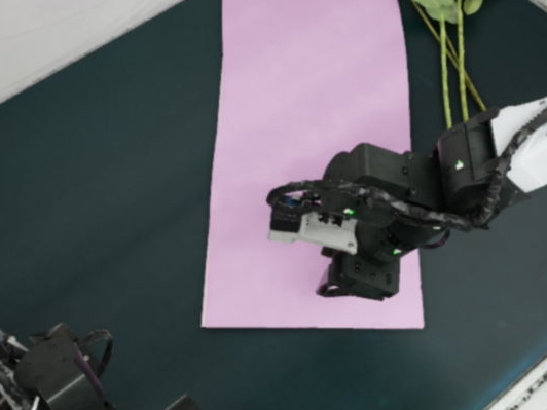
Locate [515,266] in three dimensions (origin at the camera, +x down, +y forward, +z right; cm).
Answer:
(7.3, 106.1, 28.6)

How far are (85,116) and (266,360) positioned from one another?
0.43 m

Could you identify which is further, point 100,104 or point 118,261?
point 100,104

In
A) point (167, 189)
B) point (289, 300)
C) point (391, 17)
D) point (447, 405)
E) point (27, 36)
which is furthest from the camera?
point (391, 17)

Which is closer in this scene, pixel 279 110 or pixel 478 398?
pixel 478 398

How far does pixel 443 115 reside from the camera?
119.0 cm

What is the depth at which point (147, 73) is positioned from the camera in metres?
1.24

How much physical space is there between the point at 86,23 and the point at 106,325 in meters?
0.46

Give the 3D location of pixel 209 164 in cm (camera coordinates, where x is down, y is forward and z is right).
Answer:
(-5.1, 115.3, -8.2)

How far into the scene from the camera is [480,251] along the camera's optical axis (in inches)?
42.28

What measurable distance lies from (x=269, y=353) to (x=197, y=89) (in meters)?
0.40

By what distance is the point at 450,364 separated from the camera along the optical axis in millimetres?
996

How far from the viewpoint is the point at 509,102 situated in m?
1.20

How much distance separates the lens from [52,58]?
126.9 centimetres

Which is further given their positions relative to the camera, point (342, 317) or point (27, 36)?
point (27, 36)

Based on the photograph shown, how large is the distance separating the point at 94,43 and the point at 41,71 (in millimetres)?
87

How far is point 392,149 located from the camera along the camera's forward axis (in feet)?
3.79

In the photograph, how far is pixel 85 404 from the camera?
74.0cm

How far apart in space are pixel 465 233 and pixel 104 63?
1.801 ft

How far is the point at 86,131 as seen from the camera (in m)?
1.19

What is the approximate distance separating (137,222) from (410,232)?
0.40 meters

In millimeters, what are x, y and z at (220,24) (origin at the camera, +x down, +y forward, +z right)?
(-260, 1291, -76)

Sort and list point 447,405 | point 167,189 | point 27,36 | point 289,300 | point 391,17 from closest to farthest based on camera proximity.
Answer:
point 447,405 → point 289,300 → point 167,189 → point 27,36 → point 391,17
